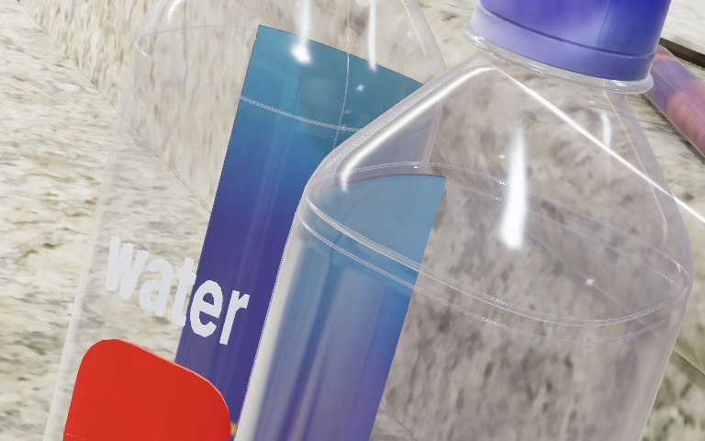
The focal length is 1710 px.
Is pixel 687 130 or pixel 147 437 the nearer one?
pixel 147 437

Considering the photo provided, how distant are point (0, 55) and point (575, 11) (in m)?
0.54

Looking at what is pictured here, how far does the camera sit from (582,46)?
0.882 feet

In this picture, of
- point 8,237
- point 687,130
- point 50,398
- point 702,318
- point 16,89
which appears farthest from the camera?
point 16,89

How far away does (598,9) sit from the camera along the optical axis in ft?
0.88

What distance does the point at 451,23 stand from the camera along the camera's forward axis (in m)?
0.51

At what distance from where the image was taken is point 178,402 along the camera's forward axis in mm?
367

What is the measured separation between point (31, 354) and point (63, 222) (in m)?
0.11

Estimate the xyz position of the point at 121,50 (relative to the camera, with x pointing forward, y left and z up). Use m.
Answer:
(0.740, 0.100, 0.074)

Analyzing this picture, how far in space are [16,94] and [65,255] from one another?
0.570 feet

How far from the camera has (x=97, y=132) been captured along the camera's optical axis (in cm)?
70.4

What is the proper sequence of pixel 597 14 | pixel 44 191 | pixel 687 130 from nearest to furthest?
pixel 597 14 < pixel 687 130 < pixel 44 191

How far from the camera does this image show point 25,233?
0.58 metres

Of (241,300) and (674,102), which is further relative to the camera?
(674,102)

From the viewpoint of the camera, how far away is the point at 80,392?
37.9 centimetres

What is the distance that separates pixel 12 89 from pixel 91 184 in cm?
10.6

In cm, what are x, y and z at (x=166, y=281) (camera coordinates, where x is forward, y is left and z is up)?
(36.3, 3.9, -1.3)

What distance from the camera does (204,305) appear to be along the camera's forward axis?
0.36 m

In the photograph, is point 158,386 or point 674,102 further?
point 674,102

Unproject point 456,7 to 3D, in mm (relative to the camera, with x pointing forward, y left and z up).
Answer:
(527, -32, 65)

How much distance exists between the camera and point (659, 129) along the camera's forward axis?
44.2 cm

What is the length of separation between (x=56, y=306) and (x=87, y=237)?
65mm

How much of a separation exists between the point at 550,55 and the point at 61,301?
0.30m
